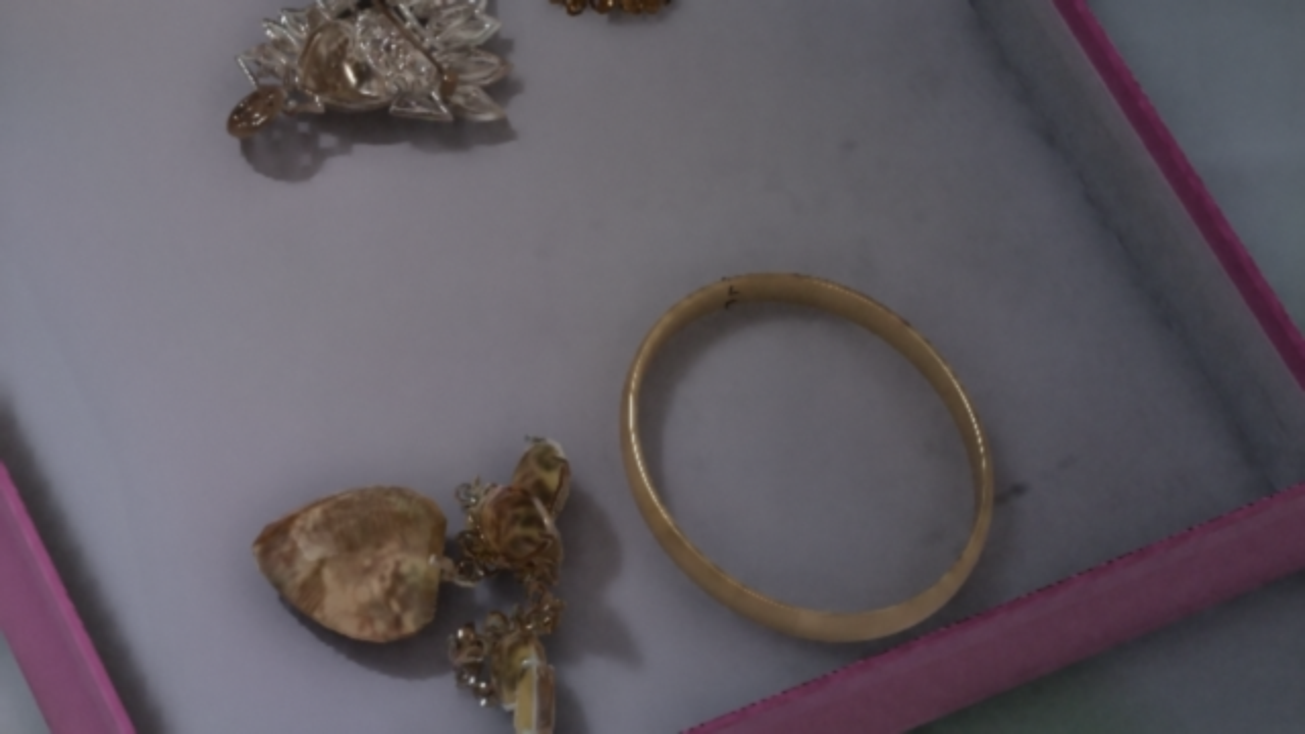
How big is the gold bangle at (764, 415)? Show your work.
True size ≈ 6.5 cm
Edges: (663, 314), (948, 599)
Apparent size = √((948 − 663)² + (599 − 314)²) = 403 px
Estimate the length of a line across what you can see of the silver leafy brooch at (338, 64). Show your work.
True size ≈ 4.1 cm
Edges: (242, 71), (491, 54)
Apparent size = √((491 − 242)² + (71 − 54)²) = 250 px
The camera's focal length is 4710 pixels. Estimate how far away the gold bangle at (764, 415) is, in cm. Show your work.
Distance from the camera = focal length × true size / apparent size = 4710 × 6.5 / 403 = 76.0 cm
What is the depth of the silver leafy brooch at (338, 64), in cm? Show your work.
Distance from the camera = focal length × true size / apparent size = 4710 × 4.1 / 250 = 77.2 cm
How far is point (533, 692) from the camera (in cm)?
68.7
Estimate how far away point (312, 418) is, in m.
0.725
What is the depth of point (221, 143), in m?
0.750
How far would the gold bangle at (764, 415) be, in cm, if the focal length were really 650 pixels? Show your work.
Distance from the camera = focal length × true size / apparent size = 650 × 6.5 / 403 = 10.5 cm
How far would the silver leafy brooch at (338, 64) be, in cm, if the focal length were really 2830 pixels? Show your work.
Distance from the camera = focal length × true size / apparent size = 2830 × 4.1 / 250 = 46.4 cm
